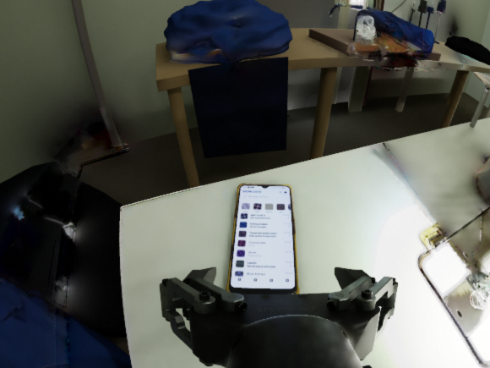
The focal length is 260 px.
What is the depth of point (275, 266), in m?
0.275
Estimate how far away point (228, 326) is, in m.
0.097
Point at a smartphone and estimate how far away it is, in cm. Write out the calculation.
Position in the image: (257, 210)
Edges: (233, 239), (293, 239)
Span in the image = 293 − 233 = 60 px
True span ≈ 7.2 cm
Distance from the camera = focal length × true span / span in the image = 260 × 7.2 / 60 = 31.2 cm
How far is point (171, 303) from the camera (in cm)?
14.0
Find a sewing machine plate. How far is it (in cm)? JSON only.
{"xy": [463, 299], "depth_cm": 23.1}
